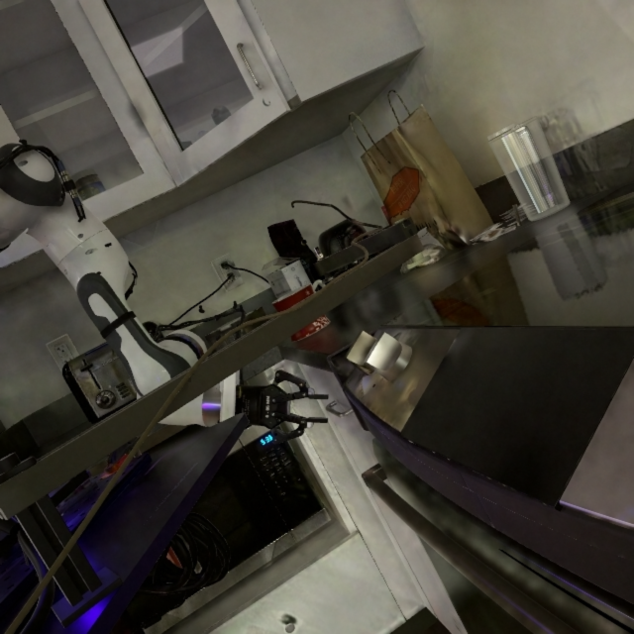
- Tell me how far into the scene the brown paper bag at (434,177) sits, measured from the camera.
[A] 2.41 m
[B] 1.29 m
[C] 4.50 m
- B
- Looking at this photo, is the point at (604,494) farther from the camera than the cabinet door at (171,71)?
[A] No
[B] Yes
- A
- Which object, the point at (294,32) or the point at (615,628), has more distance to the camera?
[A] the point at (294,32)
[B] the point at (615,628)
- A
- Compute the depth of the point at (473,624) in camera coordinates.
[A] 0.80 m
[B] 0.39 m
- A
- Which is closer to the camera if you compare the point at (100,266) and the point at (298,108)?
[A] the point at (298,108)
[B] the point at (100,266)
- B
